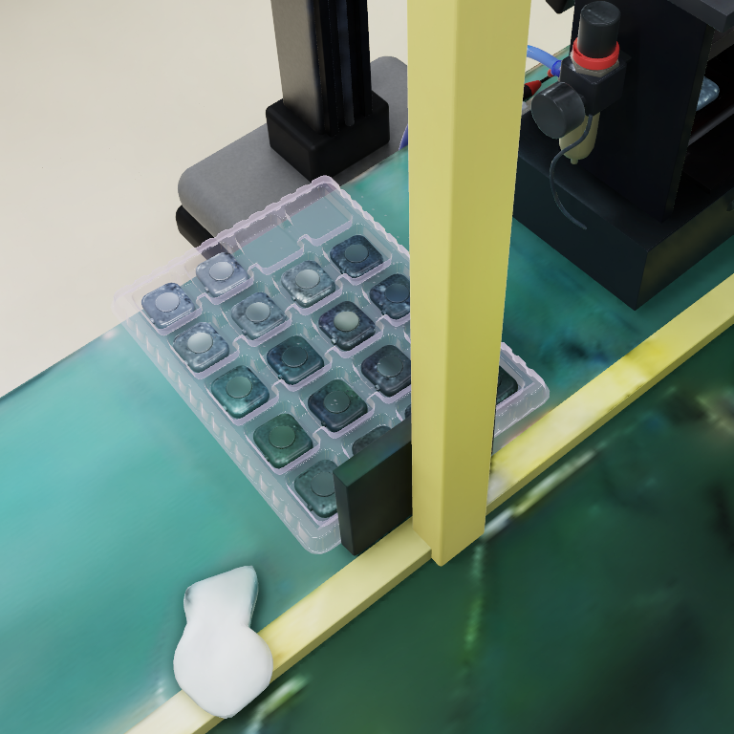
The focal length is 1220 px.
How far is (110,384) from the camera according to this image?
1.059 m

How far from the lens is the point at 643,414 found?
1.031 m

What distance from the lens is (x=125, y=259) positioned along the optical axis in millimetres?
2130

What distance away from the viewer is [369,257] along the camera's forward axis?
43.88 inches

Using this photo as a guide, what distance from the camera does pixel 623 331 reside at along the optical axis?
106.9cm

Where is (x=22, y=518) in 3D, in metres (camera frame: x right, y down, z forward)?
(-0.278, 0.122, 0.984)

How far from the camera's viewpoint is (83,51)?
246.3 cm

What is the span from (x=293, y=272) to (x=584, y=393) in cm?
28.4

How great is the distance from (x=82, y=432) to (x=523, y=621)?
39.9cm

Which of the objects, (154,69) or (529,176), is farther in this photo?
(154,69)

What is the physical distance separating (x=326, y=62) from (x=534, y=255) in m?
0.747

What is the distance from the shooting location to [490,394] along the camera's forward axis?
0.807 meters

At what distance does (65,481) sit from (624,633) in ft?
1.519

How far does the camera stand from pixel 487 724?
881 millimetres

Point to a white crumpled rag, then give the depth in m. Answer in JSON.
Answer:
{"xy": [212, 652], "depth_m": 0.897}

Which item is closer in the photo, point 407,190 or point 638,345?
point 638,345

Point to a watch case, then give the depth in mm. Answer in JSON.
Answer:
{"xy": [337, 419], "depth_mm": 1012}

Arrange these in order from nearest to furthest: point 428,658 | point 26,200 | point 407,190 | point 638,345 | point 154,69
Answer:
point 428,658
point 638,345
point 407,190
point 26,200
point 154,69

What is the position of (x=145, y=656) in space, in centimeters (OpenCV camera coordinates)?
(-16.5, 21.6, 91.1)
